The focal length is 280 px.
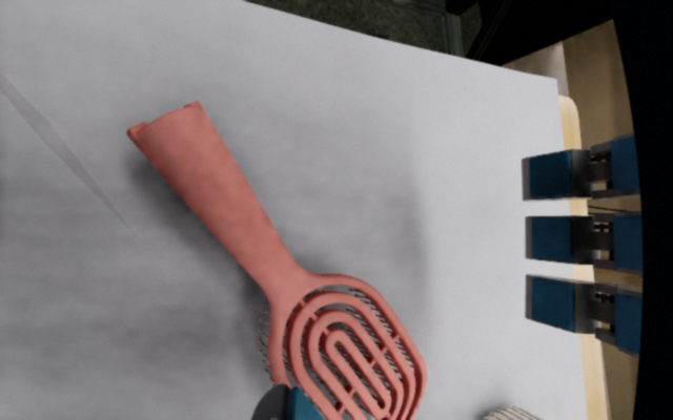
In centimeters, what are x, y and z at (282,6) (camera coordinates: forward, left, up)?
(90.2, 17.3, 64.9)

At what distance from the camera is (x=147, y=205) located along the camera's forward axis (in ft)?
0.469

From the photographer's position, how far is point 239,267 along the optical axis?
6.36 inches

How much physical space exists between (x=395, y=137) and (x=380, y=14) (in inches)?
43.88

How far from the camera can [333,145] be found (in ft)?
0.634

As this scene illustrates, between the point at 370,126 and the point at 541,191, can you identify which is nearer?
the point at 541,191

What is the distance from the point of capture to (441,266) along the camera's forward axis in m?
0.234

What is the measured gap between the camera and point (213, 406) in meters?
0.152

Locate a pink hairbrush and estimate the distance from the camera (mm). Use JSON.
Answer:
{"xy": [258, 251], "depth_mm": 138}

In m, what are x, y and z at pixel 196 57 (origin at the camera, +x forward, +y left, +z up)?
(0.156, 0.078, 0.085)

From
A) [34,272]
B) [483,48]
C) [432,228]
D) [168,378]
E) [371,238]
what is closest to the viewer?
[34,272]

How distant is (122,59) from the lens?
0.141 m

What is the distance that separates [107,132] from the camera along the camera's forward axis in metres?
0.137

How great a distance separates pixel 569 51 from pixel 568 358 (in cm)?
141.5

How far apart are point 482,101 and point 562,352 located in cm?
28.5

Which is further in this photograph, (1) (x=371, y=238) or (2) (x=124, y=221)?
(1) (x=371, y=238)

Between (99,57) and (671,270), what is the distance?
0.642 feet

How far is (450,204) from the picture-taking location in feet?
0.794
